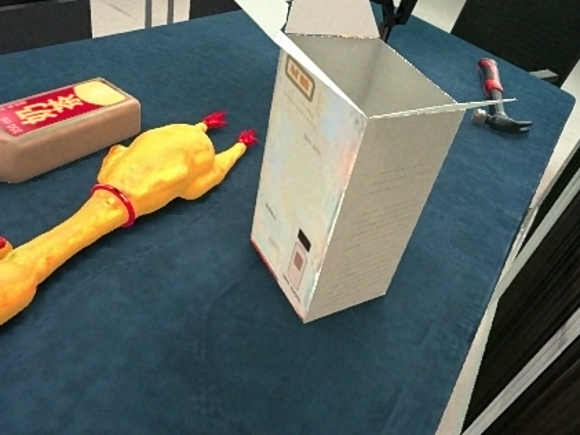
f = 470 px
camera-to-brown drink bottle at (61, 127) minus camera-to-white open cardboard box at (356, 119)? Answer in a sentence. Behind the white open cardboard box at (356, 119), at a greater camera distance, sits the brown drink bottle at (61, 127), by 18.7 cm.
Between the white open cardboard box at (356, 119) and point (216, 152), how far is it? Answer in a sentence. Point (216, 152) and the white open cardboard box at (356, 119) sit about 29.8 cm from each other.
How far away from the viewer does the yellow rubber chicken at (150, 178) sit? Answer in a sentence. Along the camera's viewing axis, the yellow rubber chicken at (150, 178) is 42.0 cm out.
